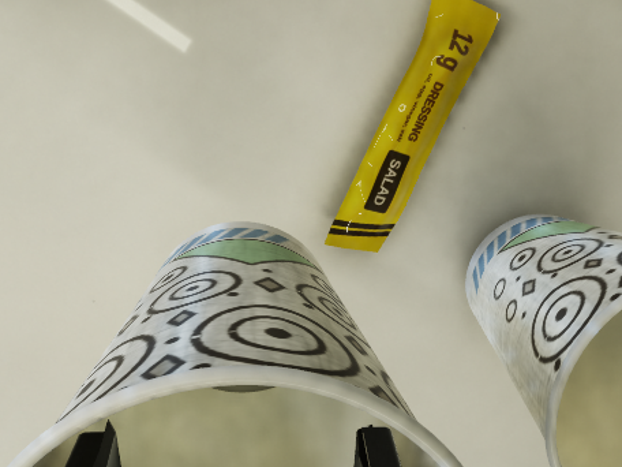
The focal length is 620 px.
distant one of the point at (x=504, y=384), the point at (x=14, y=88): The point at (x=504, y=384)
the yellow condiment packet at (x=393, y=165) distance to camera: 10.1 inches
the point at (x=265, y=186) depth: 10.4 inches
